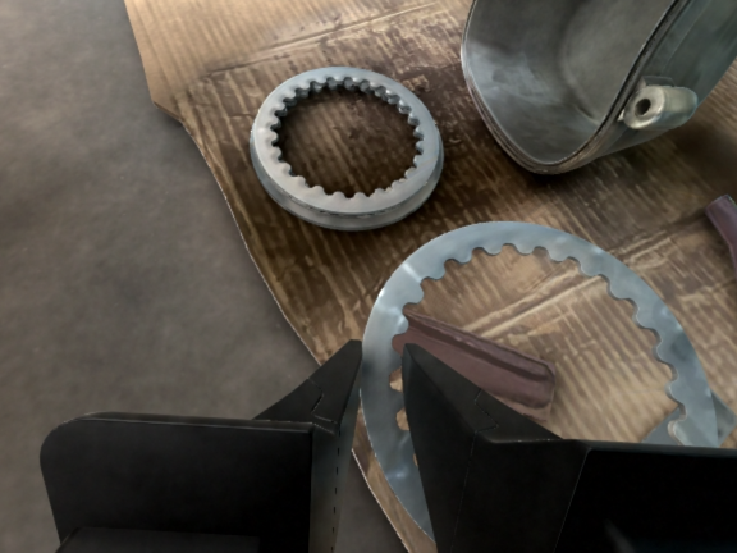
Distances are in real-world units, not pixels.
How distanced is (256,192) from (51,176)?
0.460 feet

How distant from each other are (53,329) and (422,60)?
0.999 feet

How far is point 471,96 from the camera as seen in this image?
0.244m

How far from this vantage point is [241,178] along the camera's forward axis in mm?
203

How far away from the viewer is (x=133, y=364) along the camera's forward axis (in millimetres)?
172

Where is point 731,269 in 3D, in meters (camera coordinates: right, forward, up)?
(0.222, 0.207, 0.004)

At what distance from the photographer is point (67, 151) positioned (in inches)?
8.47

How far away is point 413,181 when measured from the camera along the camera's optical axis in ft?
0.657

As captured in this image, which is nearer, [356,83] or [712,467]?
[712,467]

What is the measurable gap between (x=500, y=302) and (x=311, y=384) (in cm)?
14.9

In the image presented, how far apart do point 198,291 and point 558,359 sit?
207 mm

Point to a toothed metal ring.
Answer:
[696, 408]

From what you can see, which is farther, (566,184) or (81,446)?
(566,184)

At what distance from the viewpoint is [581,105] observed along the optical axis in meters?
0.245

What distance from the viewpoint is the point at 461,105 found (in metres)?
0.243

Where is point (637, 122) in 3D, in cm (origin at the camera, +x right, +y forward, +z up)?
(12.4, 15.4, 7.1)

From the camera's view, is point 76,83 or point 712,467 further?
point 76,83

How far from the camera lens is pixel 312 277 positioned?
18.3cm
